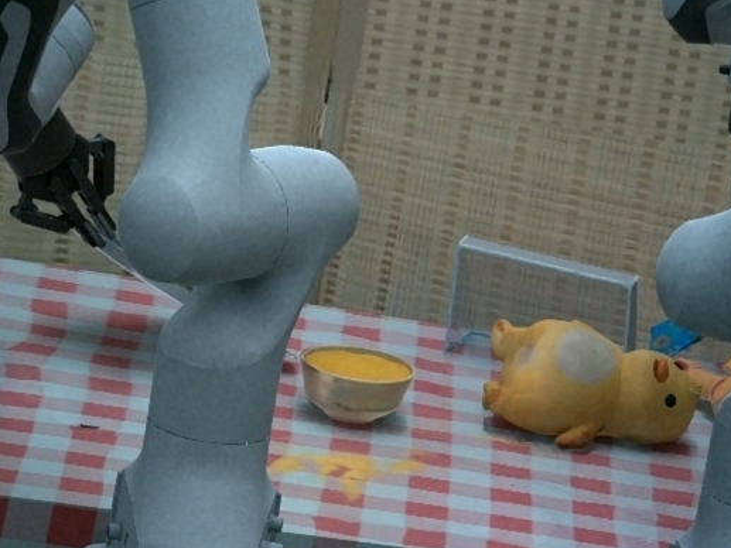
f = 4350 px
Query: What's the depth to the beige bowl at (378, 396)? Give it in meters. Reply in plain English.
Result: The beige bowl at (378, 396) sits about 4.35 metres away.
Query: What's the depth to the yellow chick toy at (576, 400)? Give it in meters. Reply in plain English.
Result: The yellow chick toy at (576, 400) sits about 4.40 metres away.
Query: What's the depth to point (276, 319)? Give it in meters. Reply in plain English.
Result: Point (276, 319) sits about 3.80 metres away.
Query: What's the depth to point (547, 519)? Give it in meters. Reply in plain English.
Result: Point (547, 519) sits about 4.19 metres away.
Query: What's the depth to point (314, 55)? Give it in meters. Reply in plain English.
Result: Point (314, 55) sits about 4.91 metres away.
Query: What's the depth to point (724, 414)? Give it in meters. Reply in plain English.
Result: Point (724, 414) sits about 3.85 metres away.
